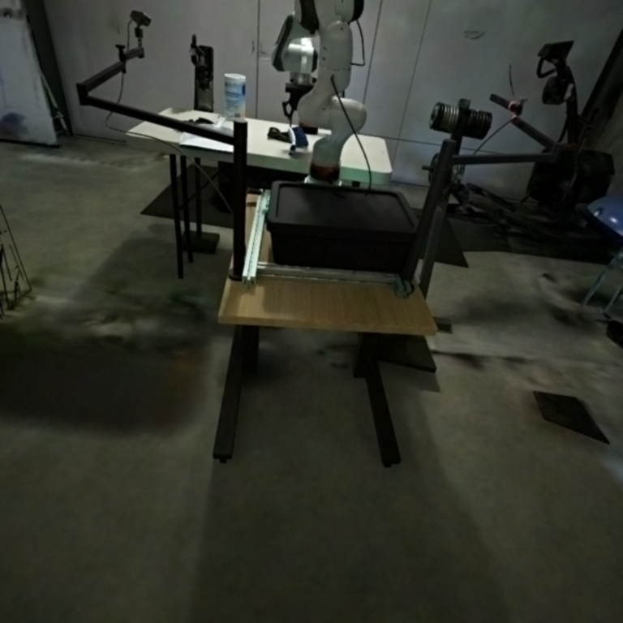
What's the distance from my viewpoint to point (372, 236)? Give it in m. 1.18
Which is closer to the camera if you compare the weight plates at pixel (439, 116) and the tote at pixel (363, 239)? tote
From where this photo was taken, how far away is the wipes canister at pixel (237, 108)? Give it in m. 2.16
Camera-to-point (513, 569) range? Give it in m. 1.38
